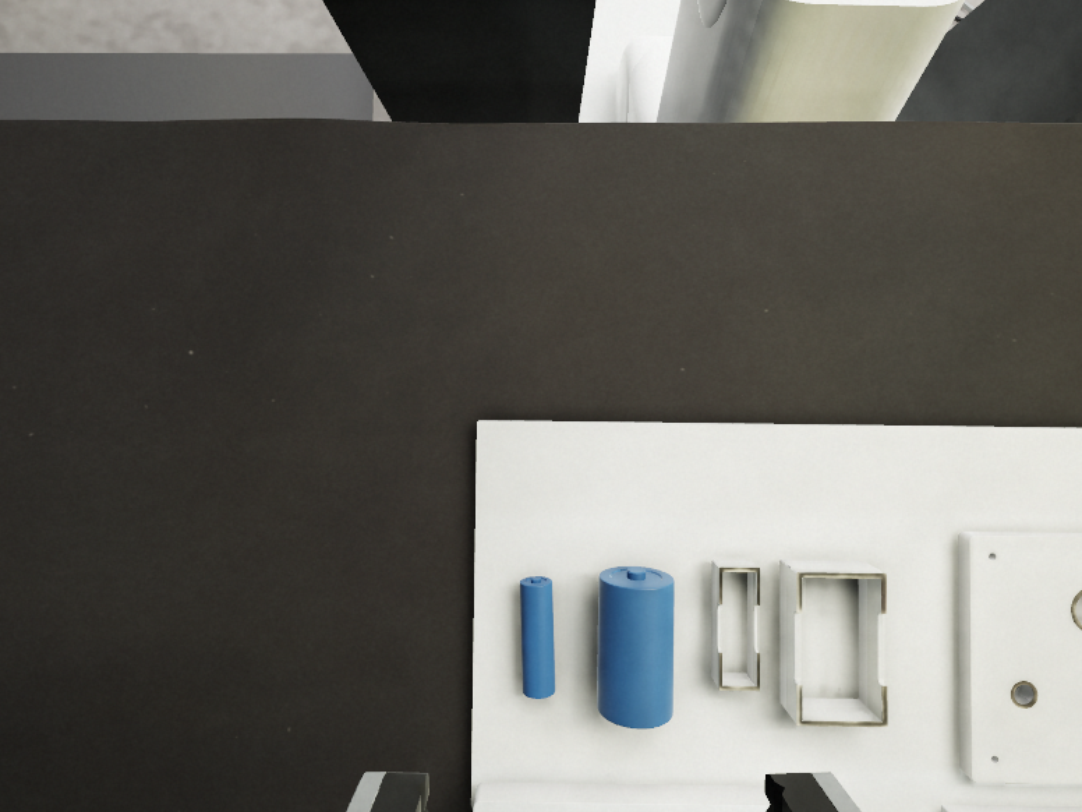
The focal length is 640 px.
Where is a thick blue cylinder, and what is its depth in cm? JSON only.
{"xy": [622, 599], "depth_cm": 26.8}
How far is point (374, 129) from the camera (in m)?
0.313
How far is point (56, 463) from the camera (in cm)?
30.8
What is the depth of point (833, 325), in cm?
30.9
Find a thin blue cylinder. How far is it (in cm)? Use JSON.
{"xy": [541, 667], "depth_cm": 28.4}
